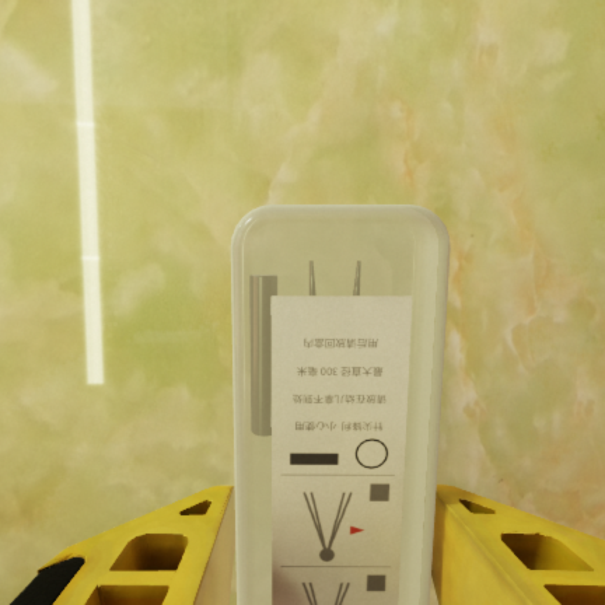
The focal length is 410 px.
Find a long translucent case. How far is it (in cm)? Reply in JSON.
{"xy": [317, 434], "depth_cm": 7.9}
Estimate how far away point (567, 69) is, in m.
0.162
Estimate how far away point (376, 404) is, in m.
0.078
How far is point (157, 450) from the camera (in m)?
0.175
